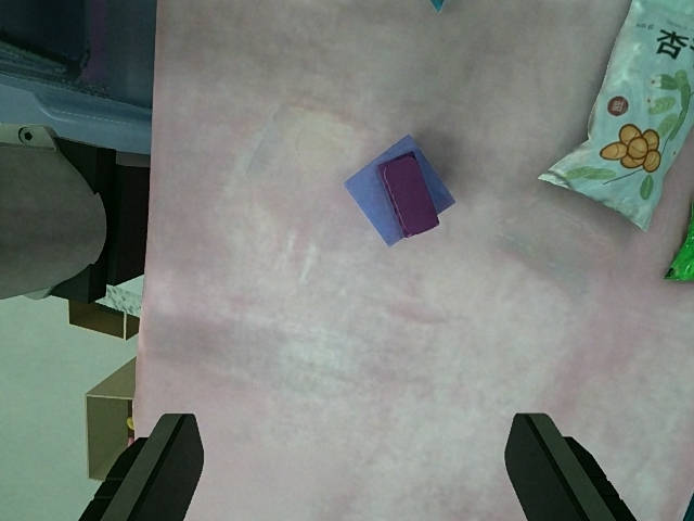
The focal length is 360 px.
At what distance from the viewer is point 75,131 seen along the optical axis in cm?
73.3

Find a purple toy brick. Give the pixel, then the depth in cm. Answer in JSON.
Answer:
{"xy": [400, 176], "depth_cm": 26.2}

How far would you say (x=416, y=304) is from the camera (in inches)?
15.52

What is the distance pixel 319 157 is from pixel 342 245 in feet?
0.311

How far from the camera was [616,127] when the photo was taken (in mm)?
306

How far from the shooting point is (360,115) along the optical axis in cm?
35.6

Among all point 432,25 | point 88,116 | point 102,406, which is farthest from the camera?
point 102,406

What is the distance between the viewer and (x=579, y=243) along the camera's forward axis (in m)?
0.368

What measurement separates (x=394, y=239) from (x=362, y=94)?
0.153 meters

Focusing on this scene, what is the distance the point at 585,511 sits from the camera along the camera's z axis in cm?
6.9

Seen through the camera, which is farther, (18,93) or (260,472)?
(18,93)

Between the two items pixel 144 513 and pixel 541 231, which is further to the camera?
pixel 541 231

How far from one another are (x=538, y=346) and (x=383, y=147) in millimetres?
277

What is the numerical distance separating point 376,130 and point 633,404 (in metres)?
0.417

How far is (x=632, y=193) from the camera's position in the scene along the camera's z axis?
1.048ft

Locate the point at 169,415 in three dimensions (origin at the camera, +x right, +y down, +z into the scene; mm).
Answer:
(-45, 40, 91)

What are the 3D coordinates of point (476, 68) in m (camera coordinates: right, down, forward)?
(0.124, -0.183, 0.340)

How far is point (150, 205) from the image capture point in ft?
1.282
